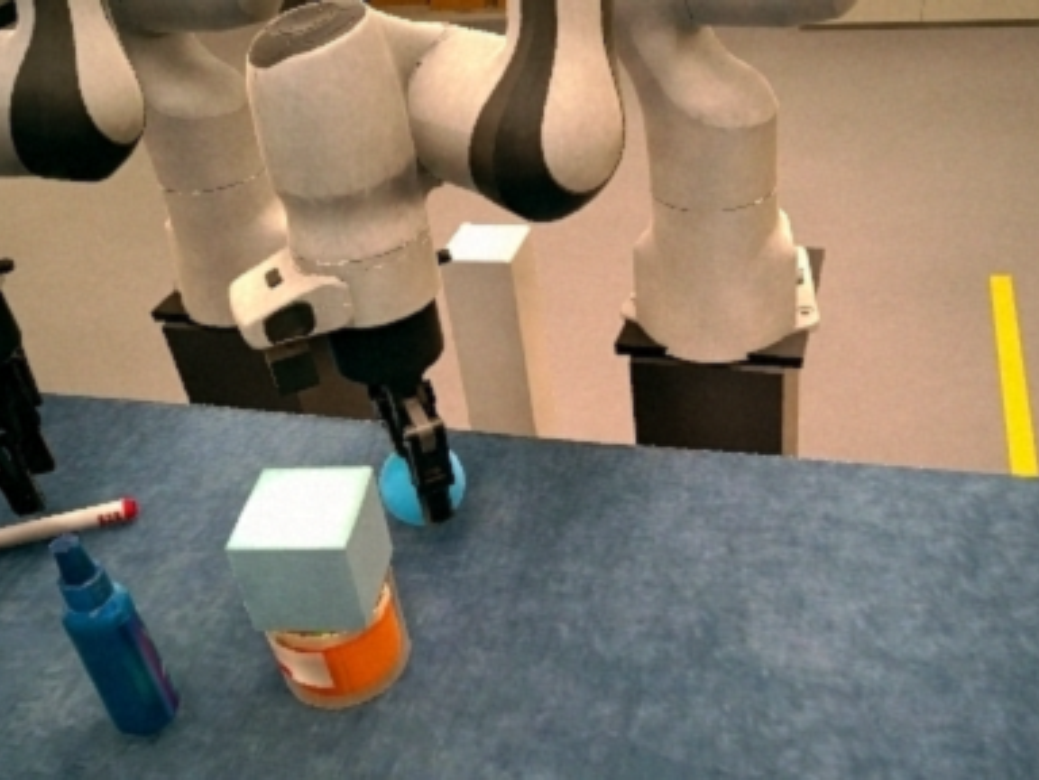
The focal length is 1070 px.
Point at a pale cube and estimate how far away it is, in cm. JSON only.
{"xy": [274, 548], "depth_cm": 60.9}
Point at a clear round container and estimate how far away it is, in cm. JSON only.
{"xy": [317, 675], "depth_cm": 66.1}
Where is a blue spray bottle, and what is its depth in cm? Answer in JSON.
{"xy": [144, 673], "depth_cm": 65.2}
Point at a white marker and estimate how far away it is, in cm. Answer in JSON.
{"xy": [22, 537], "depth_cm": 83.3}
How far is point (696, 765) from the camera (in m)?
0.623
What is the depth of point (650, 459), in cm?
85.7
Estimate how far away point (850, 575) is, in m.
0.734
